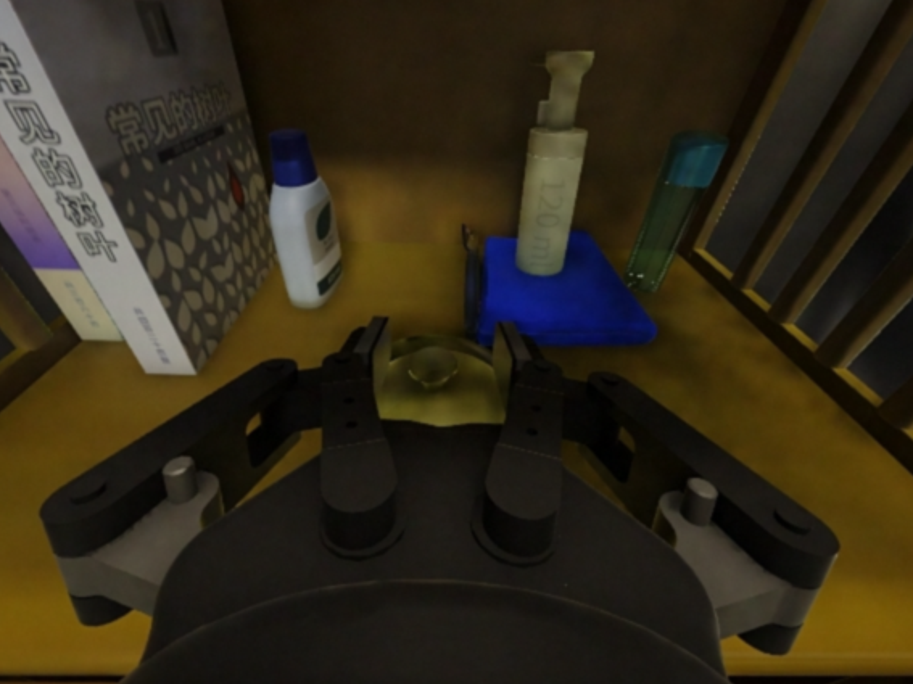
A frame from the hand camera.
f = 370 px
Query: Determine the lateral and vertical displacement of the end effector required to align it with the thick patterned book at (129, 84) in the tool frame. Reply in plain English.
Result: Jog 164 mm left and 113 mm up.
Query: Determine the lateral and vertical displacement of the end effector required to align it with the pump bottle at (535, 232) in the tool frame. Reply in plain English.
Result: Jog 81 mm right and 19 mm up.
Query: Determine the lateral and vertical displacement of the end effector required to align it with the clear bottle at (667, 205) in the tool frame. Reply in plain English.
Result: Jog 184 mm right and 44 mm up.
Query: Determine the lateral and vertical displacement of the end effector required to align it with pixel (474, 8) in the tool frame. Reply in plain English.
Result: Jog 23 mm right and 197 mm up.
